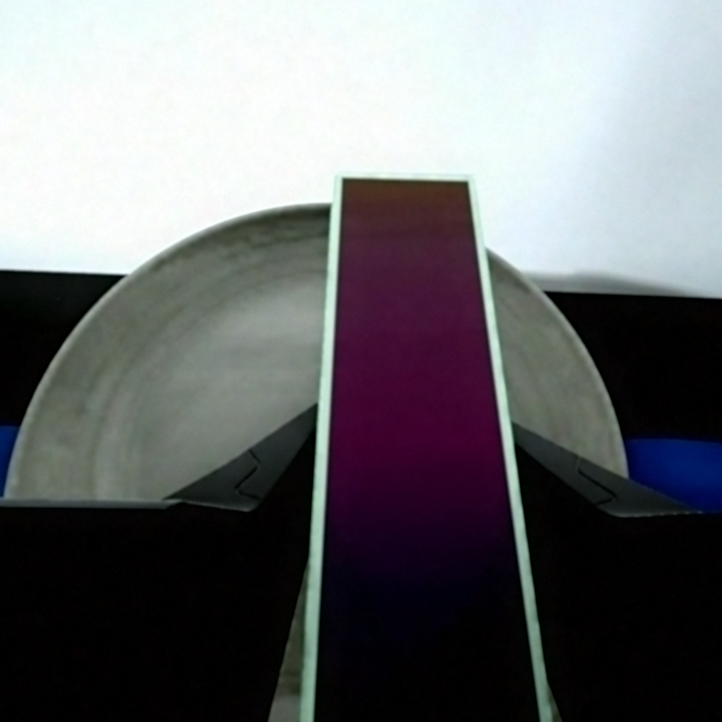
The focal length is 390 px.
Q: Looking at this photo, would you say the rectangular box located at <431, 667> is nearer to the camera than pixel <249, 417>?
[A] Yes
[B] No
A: [A]
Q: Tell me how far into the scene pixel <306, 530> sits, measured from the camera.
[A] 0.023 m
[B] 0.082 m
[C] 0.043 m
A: [B]
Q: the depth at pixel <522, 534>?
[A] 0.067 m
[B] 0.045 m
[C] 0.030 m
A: [A]
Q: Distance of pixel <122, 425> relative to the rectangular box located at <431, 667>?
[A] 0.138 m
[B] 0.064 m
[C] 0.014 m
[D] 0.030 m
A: [A]
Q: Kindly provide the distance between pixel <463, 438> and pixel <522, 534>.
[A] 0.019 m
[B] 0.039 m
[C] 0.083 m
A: [A]
